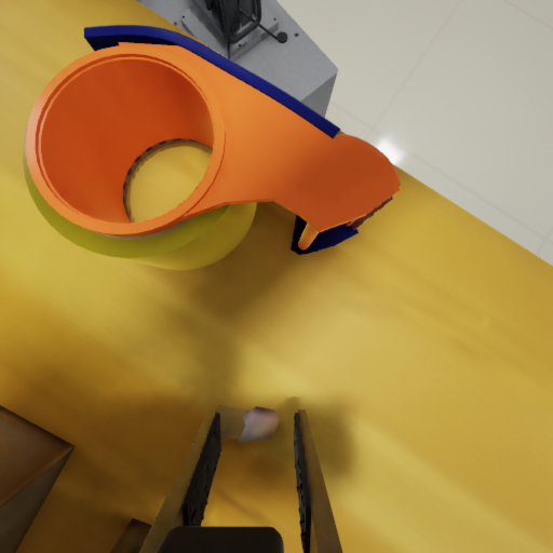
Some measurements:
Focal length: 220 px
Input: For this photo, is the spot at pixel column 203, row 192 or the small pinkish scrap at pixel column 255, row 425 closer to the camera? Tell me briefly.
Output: The closer one is the spot at pixel column 203, row 192.
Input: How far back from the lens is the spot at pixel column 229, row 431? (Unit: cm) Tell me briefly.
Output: It's 12.6 centimetres away.
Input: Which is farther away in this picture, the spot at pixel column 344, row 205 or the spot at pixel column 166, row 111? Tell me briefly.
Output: That would be the spot at pixel column 166, row 111.
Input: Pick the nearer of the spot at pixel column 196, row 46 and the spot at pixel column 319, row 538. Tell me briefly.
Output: the spot at pixel column 319, row 538
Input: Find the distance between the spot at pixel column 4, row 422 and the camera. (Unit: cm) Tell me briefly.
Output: 12.6 centimetres, roughly.
